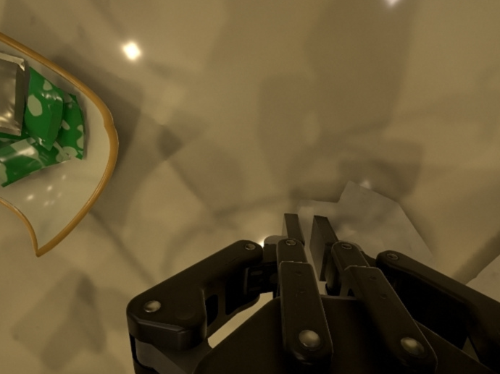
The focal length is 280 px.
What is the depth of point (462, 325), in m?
0.105
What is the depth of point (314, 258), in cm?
15.7
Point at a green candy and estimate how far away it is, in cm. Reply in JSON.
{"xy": [10, 171], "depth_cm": 15.3}
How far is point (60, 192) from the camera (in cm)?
16.3
